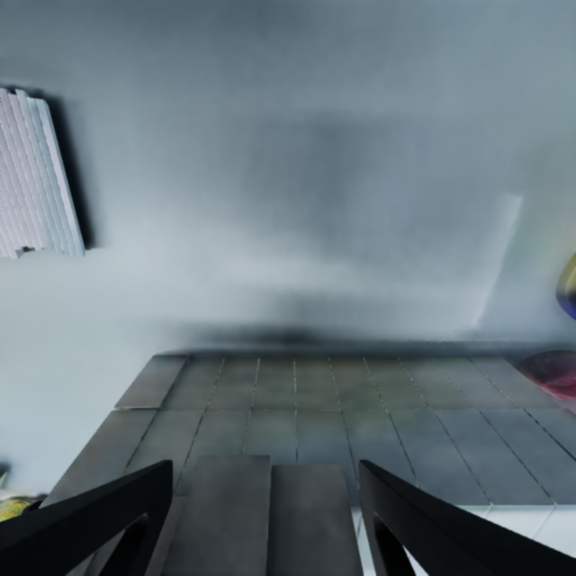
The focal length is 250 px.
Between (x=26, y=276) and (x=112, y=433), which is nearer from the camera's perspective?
(x=112, y=433)

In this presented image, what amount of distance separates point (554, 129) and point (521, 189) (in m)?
0.034

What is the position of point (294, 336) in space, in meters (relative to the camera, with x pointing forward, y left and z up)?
(0.200, -0.005, -0.038)

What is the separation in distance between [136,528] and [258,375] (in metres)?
0.121

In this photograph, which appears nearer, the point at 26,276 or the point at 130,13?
the point at 130,13

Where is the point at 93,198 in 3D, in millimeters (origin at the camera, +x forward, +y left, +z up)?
(160, 123, 57)

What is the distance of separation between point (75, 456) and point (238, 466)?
10.58 inches

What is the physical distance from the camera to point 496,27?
0.424 feet

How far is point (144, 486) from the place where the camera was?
68mm

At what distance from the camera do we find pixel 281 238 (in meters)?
0.170

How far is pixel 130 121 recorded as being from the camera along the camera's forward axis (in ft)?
0.473

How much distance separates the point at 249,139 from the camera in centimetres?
14.8

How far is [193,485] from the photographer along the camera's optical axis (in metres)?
0.090

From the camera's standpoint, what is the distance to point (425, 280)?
0.183 metres

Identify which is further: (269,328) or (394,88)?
(269,328)

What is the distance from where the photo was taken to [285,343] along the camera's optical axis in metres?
0.203

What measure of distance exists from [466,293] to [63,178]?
27.0 centimetres
